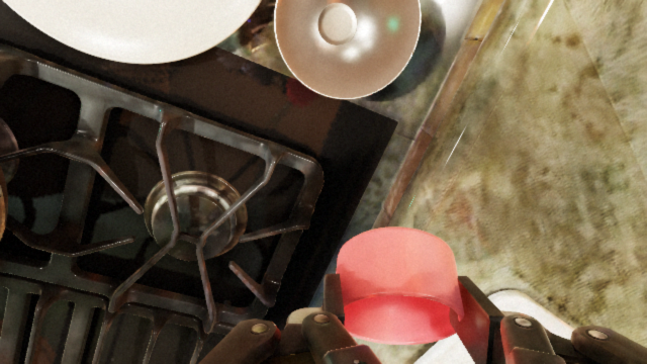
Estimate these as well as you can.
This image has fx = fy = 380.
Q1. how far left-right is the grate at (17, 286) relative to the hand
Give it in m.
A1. 0.355 left

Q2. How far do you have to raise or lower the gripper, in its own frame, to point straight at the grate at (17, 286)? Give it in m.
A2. 0.097 down

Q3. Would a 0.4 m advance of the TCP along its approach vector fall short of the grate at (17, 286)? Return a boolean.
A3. false

